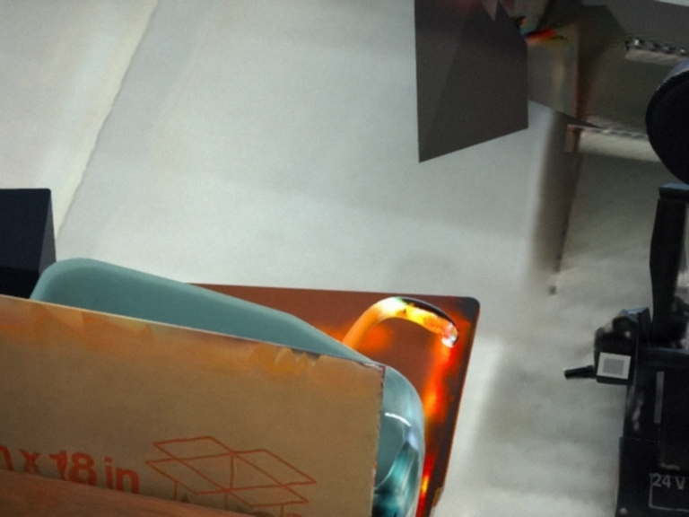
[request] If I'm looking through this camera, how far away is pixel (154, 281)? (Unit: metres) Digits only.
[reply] 2.40
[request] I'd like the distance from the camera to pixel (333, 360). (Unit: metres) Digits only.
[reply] 2.12
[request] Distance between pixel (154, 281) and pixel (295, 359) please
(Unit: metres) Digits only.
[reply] 0.31
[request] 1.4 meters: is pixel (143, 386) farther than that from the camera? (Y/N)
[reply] Y
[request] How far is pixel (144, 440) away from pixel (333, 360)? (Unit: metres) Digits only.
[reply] 0.20
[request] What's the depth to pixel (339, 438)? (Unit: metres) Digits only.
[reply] 2.15
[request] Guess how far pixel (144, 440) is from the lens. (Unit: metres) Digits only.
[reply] 2.21
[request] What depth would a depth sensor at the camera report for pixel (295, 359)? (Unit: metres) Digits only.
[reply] 2.13
